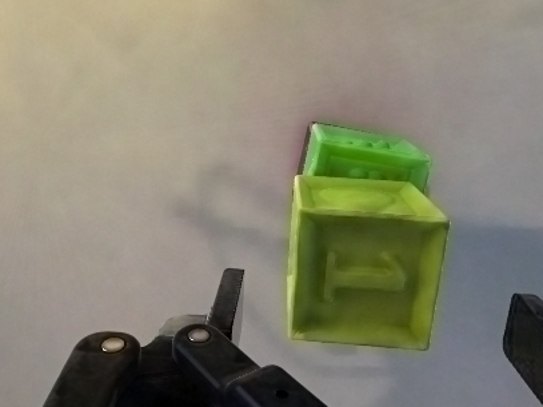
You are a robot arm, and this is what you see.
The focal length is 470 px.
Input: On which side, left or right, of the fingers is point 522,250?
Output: right
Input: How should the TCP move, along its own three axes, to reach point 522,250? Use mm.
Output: right: 140, then down: 53, then forward: 168
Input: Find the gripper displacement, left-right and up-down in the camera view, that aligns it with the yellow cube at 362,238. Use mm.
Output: left: 1, then up: 15
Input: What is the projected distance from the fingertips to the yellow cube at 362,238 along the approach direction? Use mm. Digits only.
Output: 10
